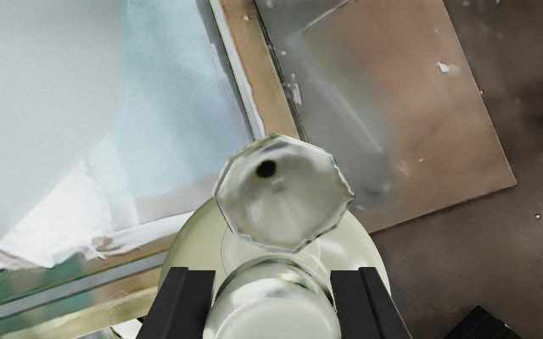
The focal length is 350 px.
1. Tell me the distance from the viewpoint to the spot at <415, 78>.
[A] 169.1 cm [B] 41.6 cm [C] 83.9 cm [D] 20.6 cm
B
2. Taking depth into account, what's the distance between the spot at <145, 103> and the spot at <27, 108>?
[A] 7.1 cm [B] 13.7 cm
B
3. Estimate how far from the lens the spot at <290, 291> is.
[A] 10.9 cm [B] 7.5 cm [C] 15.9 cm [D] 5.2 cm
B
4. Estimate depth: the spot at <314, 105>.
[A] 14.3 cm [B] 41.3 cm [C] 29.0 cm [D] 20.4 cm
B
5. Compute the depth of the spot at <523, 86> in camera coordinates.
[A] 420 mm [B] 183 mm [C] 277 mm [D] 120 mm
A
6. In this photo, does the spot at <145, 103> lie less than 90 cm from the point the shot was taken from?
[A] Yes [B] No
A
